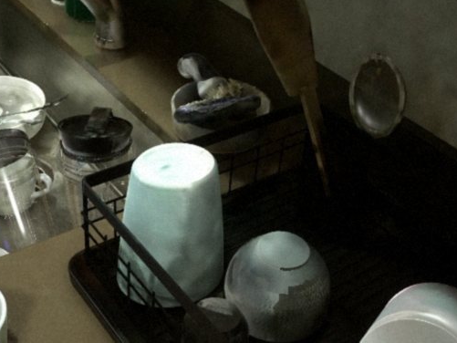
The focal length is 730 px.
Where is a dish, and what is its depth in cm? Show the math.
Position in the image: (269, 296)
Edges: (247, 242), (312, 333)
Apparent size = √((312 − 247)² + (333 − 242)²) = 112 px
Physical size ≈ 10.0 cm
Distance = focal length × physical size / apparent size = 730 × 10.0 / 112 = 65.2 cm
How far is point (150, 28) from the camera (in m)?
1.21
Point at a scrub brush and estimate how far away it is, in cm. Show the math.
Position in the image: (205, 81)
Edges: (198, 93), (216, 70)
Apparent size = √((216 − 198)² + (93 − 70)²) = 29 px
Physical size ≈ 4.0 cm
Distance = focal length × physical size / apparent size = 730 × 4.0 / 29 = 100.7 cm
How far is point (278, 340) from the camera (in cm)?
65.5
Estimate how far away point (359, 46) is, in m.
0.86
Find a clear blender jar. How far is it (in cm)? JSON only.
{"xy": [28, 216], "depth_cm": 94.3}
